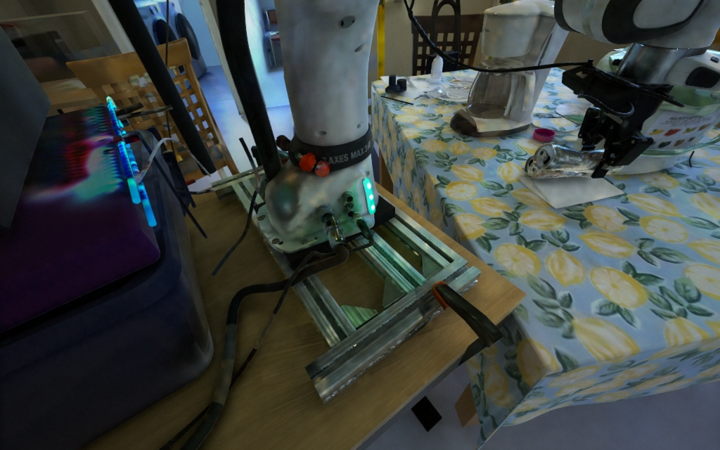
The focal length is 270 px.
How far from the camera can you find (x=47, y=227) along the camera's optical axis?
209mm

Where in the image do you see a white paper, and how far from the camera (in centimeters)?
(561,197), 61.6 centimeters

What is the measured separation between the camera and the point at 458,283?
38.5 cm

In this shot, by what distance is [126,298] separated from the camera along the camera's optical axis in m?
0.209

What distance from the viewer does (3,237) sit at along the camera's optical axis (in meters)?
0.203

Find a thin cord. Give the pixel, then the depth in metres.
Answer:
[294, 275], 0.371 metres

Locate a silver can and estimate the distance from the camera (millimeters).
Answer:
[565,155], 523 millimeters

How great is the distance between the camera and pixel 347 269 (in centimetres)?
46.0

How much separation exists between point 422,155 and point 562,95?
2.367ft

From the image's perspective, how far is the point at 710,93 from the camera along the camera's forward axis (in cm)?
50.6

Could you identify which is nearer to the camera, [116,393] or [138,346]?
[138,346]

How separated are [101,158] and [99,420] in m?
0.278

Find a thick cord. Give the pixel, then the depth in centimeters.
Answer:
[204, 425], 29.5 centimeters

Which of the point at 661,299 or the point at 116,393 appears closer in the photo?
the point at 116,393

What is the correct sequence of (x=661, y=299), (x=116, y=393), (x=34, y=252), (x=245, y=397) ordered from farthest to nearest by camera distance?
(x=661, y=299) > (x=245, y=397) > (x=116, y=393) > (x=34, y=252)

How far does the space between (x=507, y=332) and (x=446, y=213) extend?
285 millimetres

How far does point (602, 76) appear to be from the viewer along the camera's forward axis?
0.417 metres

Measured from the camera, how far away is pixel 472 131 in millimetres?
844

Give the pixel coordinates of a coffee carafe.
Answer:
(482, 103)

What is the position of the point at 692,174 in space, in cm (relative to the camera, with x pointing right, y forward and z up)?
(80.4, 65.5, 12.3)

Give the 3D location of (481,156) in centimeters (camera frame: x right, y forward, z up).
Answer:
(34.7, 77.4, 19.6)

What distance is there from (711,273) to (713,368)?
0.687ft
